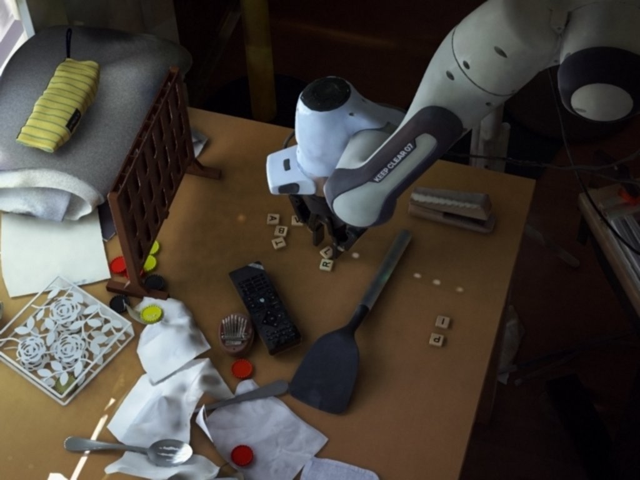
Q: Is point 541,92 farther from the camera than the spatula at 334,375, or is it the other way around?
A: point 541,92
Q: Where along the depth axis is the white crumpled cloth at 162,335, counting from the camera in feet? Round it. Just the number.
A: 6
Q: Is point 595,421 in front of the pencil case at 75,82, as seen from the camera?
A: no
Q: Tell me if the napkin at 165,407 is nearer to the camera than 10 ft.
A: yes
Q: Tell me how far into the scene point 592,266 sits, measured from the camera. In feet, please. Round it. Just the number.
A: 9
Q: What's the camera's distance to point 289,69 in feet? Round it. Just the number.
A: 11
